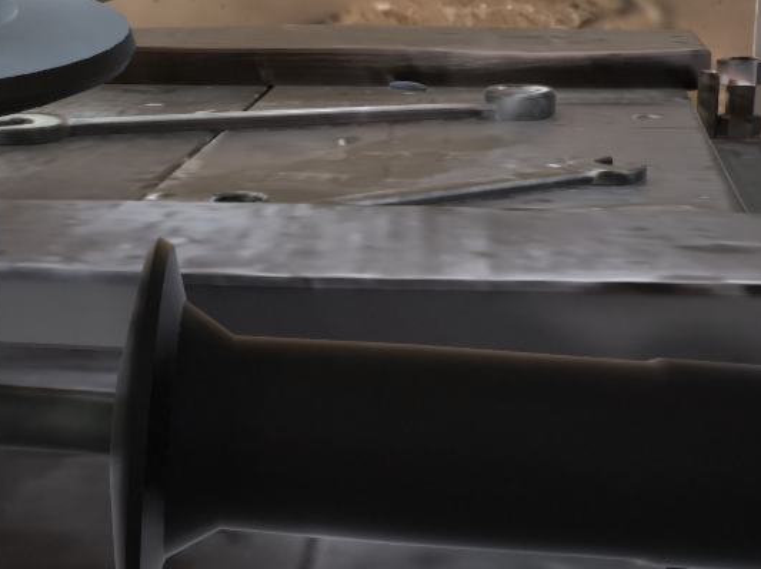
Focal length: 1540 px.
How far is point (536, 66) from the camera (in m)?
0.751
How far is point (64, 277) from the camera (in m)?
0.359
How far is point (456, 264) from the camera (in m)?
0.359
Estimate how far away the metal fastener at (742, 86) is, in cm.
77.0
